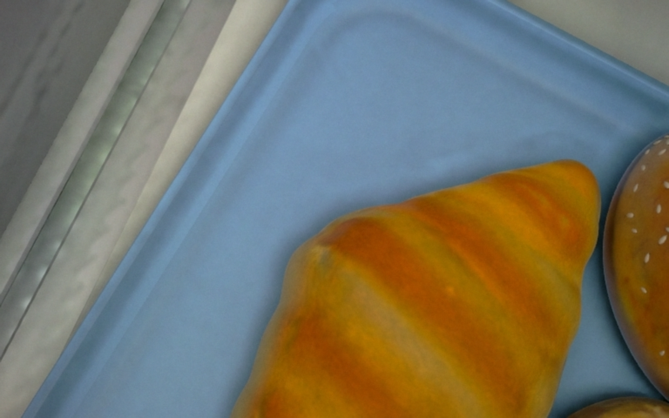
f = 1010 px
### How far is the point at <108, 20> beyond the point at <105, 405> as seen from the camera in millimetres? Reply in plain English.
How much farther the point at <108, 20> is than the point at <105, 405> from the camera: 117 mm.

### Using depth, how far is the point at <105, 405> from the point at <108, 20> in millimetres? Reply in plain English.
The segment joining the point at <105, 405> and the point at <108, 20> has a length of 182 mm.

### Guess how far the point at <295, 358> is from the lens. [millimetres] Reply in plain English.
The camera is separated from the point at <295, 358> by 267 mm.

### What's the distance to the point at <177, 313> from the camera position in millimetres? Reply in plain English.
From where the picture was taken, the point at <177, 313> is about 308 mm away.

